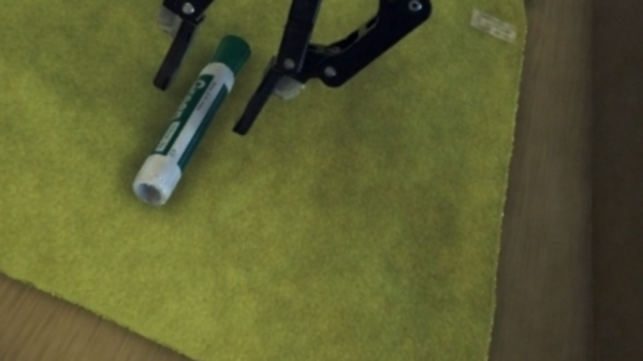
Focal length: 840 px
Prompt: Does the marker at pixel [204, 106] fit in 40 millimeters of space side to side? Answer yes or no.
Response: yes

